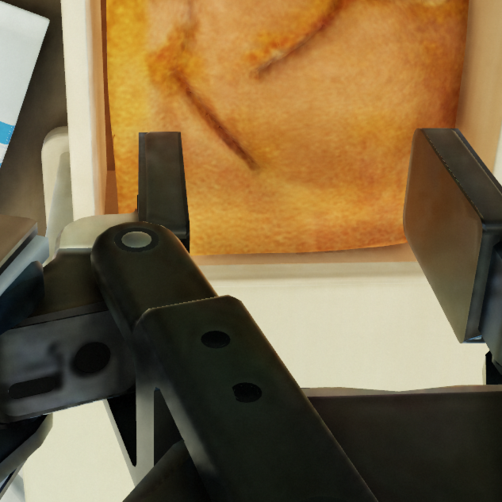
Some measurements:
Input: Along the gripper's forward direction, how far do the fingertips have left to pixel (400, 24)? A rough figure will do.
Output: About 8 cm.
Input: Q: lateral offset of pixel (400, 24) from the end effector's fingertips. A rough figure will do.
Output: 4 cm to the right.
